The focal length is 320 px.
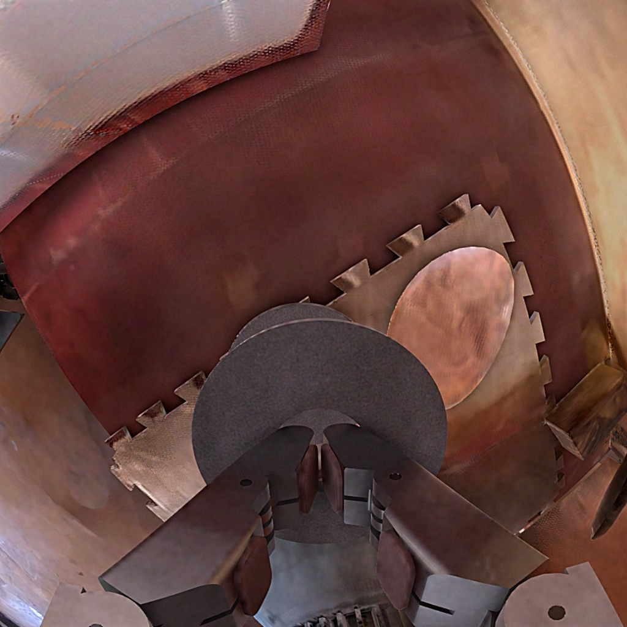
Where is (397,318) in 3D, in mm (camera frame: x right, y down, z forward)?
(78, 5, 294)

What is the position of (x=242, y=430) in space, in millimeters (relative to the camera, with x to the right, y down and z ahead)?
(-39, 64, 167)

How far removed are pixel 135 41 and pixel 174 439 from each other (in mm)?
366

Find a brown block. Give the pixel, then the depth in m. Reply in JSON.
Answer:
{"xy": [607, 386], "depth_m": 0.321}

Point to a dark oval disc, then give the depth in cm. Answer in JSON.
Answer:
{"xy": [606, 518], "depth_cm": 24.3}

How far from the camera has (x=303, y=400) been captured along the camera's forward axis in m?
0.165

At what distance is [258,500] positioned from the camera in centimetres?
10.4

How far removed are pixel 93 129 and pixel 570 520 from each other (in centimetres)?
88.9

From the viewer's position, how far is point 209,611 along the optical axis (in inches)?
2.39

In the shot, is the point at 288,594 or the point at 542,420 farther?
the point at 542,420

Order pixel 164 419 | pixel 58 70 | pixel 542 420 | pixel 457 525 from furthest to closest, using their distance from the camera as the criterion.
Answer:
1. pixel 542 420
2. pixel 164 419
3. pixel 58 70
4. pixel 457 525

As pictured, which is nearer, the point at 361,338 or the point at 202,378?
the point at 361,338

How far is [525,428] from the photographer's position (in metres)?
0.361

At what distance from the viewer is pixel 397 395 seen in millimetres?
165

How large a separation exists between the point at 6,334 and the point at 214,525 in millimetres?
680

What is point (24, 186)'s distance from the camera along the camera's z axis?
0.210 m

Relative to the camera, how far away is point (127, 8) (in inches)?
3.98

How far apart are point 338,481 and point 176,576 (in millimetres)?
82

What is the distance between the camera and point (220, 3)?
0.445ft
